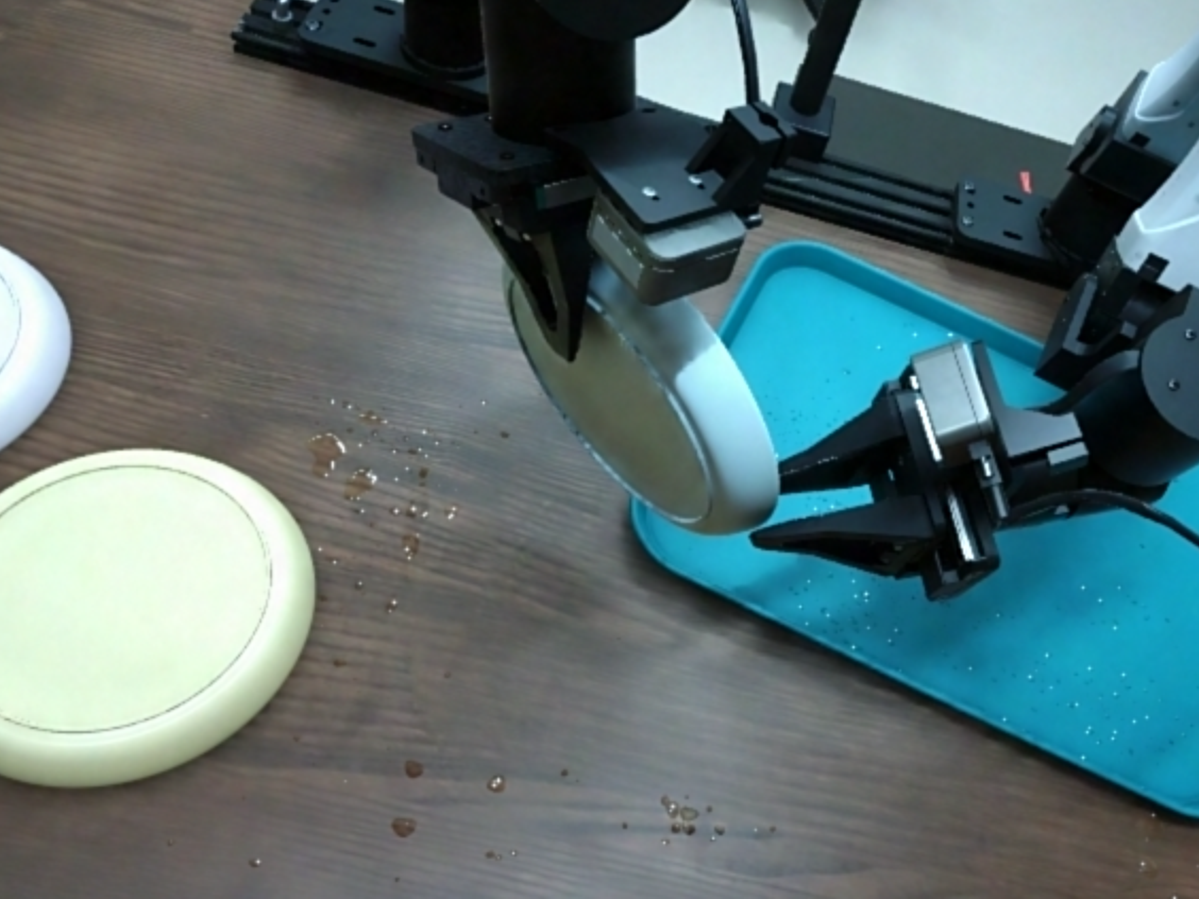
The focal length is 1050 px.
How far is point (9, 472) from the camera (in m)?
0.565
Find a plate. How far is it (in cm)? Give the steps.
Location: (64, 600)
Edges: (116, 451), (116, 783)
Span in pixels = 783 − 451 = 332 px
True span ≈ 17.3 cm
Depth = focal length × true span ÷ span in pixels = 1050 × 17.3 ÷ 332 = 54.7 cm
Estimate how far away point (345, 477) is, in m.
0.609
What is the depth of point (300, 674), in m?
0.544
